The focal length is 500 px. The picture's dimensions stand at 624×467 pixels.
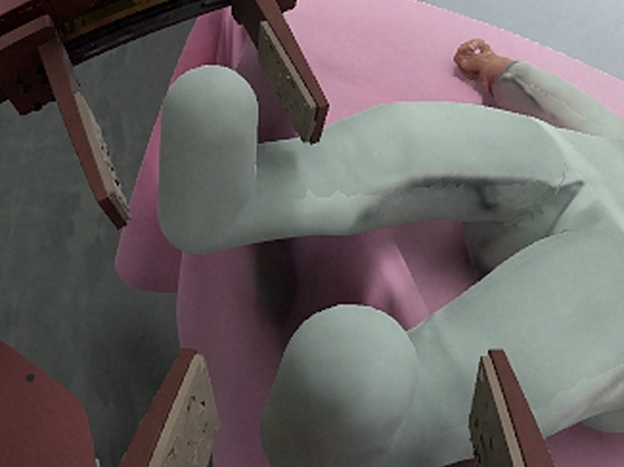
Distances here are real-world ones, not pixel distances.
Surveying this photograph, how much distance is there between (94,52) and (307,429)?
0.530 feet

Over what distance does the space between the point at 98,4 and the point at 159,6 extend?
2.5 cm

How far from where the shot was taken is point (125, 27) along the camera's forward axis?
17.2 cm

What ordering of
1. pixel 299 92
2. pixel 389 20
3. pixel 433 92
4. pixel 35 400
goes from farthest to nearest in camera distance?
pixel 35 400
pixel 389 20
pixel 433 92
pixel 299 92

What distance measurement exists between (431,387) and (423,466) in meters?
0.023

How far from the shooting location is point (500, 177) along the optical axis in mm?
186

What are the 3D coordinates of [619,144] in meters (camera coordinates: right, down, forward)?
(0.169, -0.056, 0.241)

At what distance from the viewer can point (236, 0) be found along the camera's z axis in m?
0.178

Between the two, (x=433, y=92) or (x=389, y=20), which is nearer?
(x=433, y=92)

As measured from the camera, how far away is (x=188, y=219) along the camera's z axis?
0.152 m

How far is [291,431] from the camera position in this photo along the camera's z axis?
0.097 metres

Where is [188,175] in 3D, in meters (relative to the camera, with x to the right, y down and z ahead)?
(-0.035, -0.017, 0.138)

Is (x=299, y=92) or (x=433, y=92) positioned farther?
(x=433, y=92)

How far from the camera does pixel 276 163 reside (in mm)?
171

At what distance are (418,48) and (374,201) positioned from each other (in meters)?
0.287

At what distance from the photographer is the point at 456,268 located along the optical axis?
220 mm

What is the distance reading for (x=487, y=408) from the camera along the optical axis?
9.4cm
